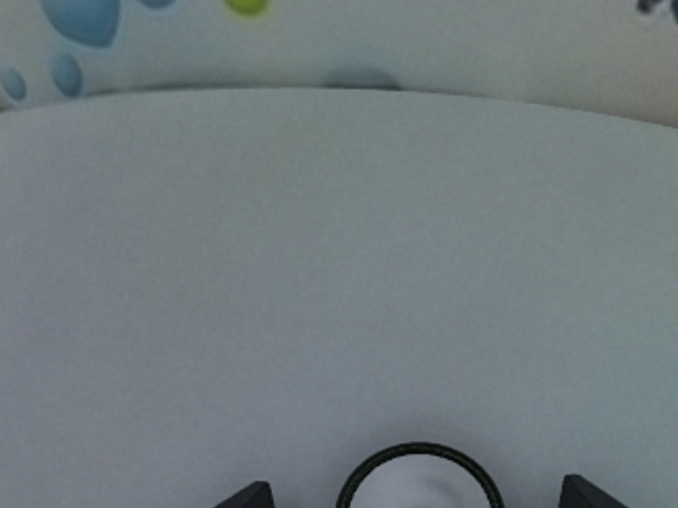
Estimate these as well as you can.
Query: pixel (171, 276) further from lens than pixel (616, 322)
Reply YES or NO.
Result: YES
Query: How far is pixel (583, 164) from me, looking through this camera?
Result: around 7.3 inches
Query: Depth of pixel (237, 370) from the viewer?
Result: around 5.6 inches
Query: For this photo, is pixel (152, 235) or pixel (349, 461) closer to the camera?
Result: pixel (349, 461)
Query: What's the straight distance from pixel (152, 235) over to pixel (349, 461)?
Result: around 4.5 inches
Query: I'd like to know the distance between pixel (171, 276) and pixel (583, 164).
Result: around 6.1 inches
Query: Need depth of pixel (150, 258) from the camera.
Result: around 7.1 inches
